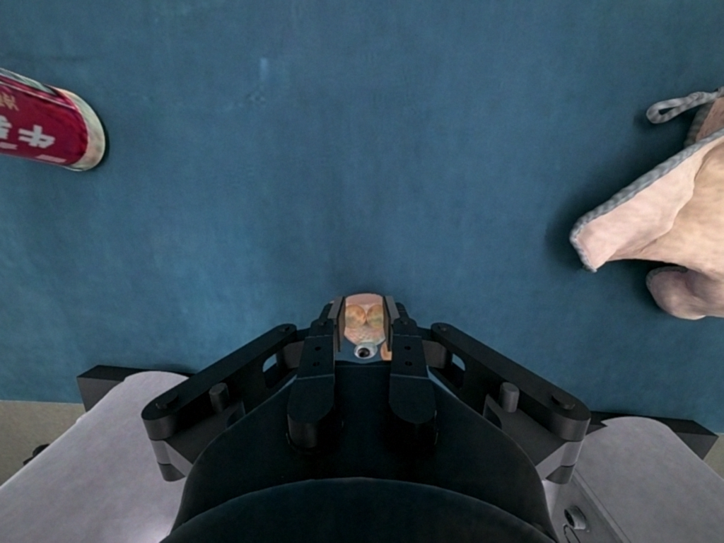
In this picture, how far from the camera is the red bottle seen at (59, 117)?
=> It's about 147 millimeters away.
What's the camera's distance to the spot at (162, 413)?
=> Depth: 61 millimeters.
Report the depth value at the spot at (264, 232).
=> It's 193 millimeters away.
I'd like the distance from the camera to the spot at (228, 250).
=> Approximately 198 millimeters.
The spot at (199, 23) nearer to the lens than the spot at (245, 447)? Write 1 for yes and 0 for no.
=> 0
